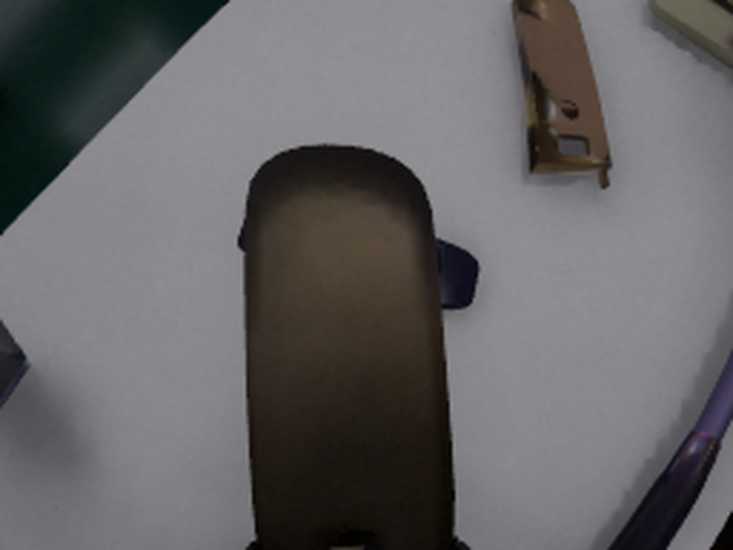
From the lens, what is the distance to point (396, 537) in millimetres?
84

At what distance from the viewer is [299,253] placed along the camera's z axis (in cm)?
8.8

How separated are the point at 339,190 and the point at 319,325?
0.079ft

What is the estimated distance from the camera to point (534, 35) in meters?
0.207

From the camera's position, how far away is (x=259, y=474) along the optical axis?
0.273 ft

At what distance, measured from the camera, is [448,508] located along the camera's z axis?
0.085 m

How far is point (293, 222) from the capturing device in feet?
0.291

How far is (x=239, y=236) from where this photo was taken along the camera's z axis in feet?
0.674

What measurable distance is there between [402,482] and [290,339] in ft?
0.104

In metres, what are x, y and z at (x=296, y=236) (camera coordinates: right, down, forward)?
(-0.012, -0.007, 0.088)

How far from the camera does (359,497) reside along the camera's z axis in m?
0.084

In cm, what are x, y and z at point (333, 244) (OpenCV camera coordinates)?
(-0.6, -0.5, 8.9)

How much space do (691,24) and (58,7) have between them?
37.6cm

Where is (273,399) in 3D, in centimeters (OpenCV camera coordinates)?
(-1.6, 2.1, 8.5)

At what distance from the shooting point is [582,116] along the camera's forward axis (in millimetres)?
198

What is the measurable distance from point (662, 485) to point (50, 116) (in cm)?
33.3

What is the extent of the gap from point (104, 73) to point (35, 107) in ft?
0.153

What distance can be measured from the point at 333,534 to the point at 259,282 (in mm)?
46
